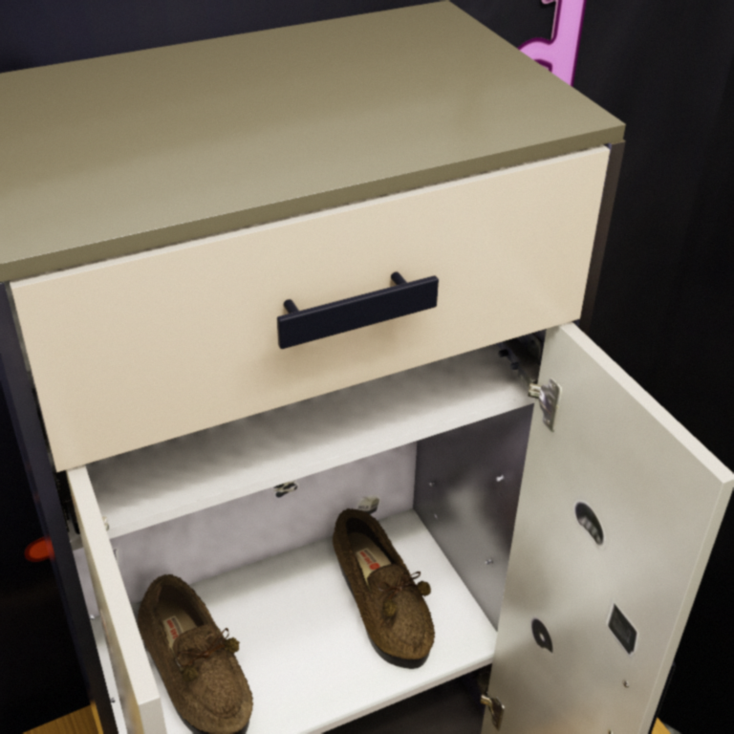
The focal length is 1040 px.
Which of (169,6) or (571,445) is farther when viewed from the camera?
(169,6)

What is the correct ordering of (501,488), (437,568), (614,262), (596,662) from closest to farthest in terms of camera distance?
1. (596,662)
2. (501,488)
3. (437,568)
4. (614,262)

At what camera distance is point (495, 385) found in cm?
113.1

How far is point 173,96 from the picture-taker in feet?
3.029

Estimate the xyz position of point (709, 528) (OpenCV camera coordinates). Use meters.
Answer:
(0.290, 0.136, 0.883)

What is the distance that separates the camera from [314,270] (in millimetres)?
833

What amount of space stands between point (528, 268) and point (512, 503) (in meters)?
0.412

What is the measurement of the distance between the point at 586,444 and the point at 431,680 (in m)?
0.484

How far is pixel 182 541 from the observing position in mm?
1403

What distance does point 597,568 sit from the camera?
106.7cm

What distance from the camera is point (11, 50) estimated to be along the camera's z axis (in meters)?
1.078

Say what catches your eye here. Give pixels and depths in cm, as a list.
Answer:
- brown plush slipper (377, 597): 137.3 cm

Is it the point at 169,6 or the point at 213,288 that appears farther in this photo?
the point at 169,6

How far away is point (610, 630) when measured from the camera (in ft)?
3.541

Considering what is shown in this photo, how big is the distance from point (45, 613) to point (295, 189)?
1006 mm

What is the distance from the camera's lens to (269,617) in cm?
142.1

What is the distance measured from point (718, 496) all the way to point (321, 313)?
360 millimetres

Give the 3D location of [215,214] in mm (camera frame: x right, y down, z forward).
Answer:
(-112, -112, 770)
